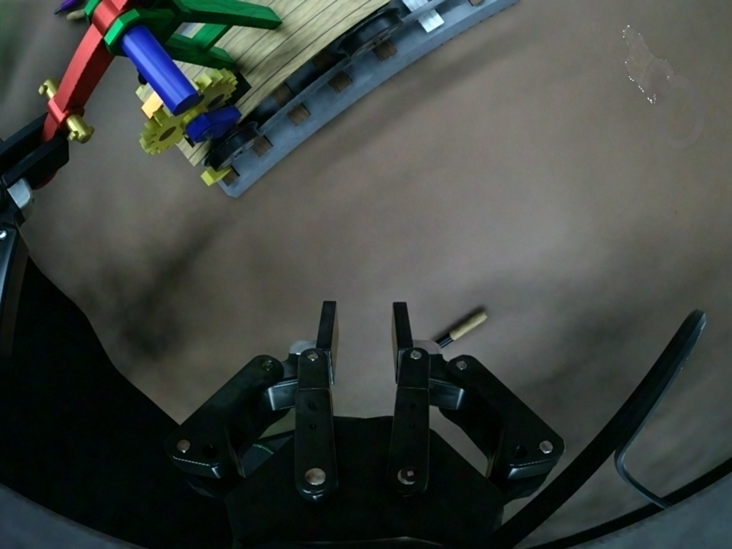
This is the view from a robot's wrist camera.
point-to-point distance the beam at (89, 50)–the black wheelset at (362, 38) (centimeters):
16
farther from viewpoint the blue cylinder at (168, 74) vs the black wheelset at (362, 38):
black wheelset
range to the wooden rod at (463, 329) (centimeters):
36
